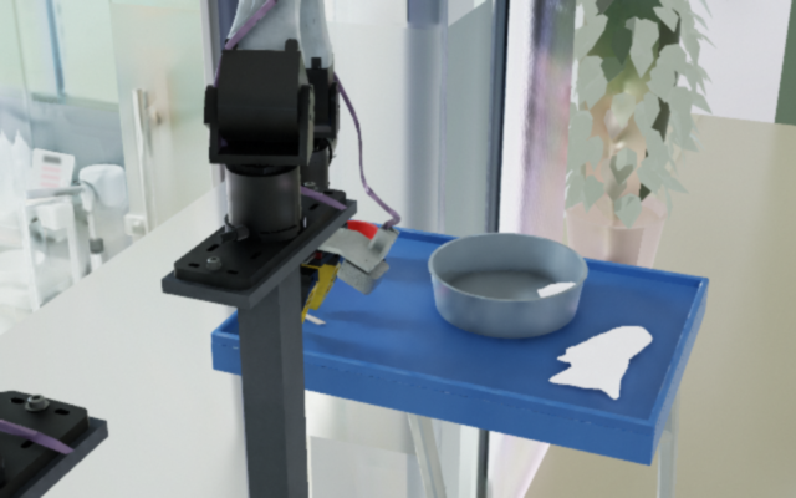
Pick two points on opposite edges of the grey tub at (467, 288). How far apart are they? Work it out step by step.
Actual size ≈ 16.5 cm
Opposite edges: (432, 285), (583, 285)
Size in pixels = 583 - 432 = 151 px
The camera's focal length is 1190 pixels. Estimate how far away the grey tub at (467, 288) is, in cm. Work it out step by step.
Depth = focal length × actual size / size in pixels = 1190 × 16.5 / 151 = 130.0 cm
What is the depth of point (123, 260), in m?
1.562
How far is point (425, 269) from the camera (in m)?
1.450
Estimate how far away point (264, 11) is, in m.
0.985
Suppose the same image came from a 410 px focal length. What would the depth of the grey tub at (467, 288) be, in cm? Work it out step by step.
Depth = focal length × actual size / size in pixels = 410 × 16.5 / 151 = 44.8 cm
